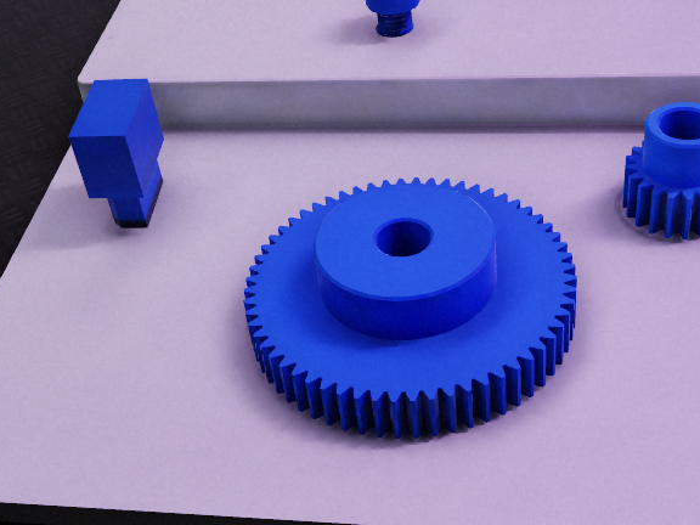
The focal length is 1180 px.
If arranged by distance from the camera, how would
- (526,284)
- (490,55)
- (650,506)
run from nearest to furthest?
1. (650,506)
2. (526,284)
3. (490,55)

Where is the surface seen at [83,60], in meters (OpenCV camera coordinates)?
(-0.075, -0.057, 0.329)

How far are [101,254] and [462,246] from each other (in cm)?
8.4

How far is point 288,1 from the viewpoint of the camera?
0.30 m

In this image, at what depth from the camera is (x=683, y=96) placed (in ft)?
0.85

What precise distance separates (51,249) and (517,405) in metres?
0.11

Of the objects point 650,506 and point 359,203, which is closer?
point 650,506

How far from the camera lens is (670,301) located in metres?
0.23

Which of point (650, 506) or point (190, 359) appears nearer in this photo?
point (650, 506)

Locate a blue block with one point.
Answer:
[133, 174]

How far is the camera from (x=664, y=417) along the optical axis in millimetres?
205

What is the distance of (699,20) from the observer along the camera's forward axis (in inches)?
10.76

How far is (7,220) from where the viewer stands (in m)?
0.28

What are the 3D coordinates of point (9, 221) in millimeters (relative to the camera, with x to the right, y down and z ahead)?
(-80, -10, 276)

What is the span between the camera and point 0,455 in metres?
0.21

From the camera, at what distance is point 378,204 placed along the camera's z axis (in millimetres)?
225

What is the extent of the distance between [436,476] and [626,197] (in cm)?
8.0

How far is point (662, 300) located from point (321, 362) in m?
0.07
